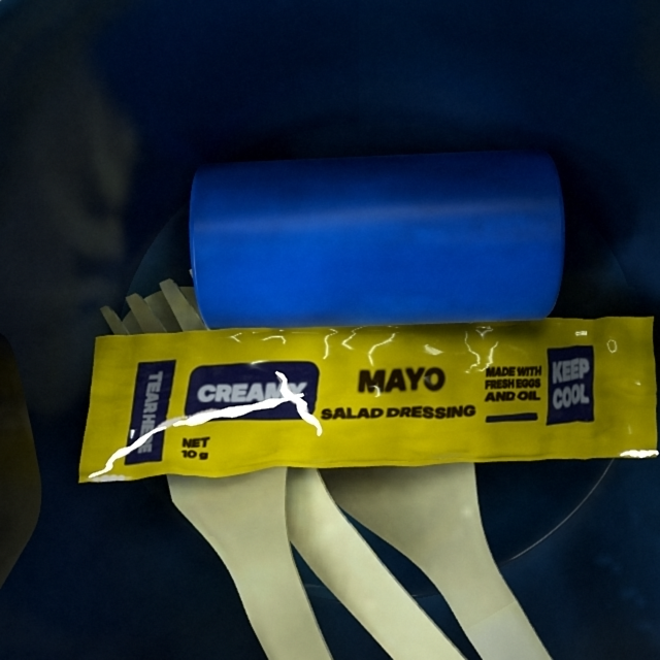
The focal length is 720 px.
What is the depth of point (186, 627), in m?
0.16
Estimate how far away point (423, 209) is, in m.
0.11
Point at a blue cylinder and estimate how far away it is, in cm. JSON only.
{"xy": [446, 245], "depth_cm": 11.4}
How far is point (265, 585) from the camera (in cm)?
13.1
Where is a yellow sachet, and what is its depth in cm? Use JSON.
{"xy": [459, 382], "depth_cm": 13.2}
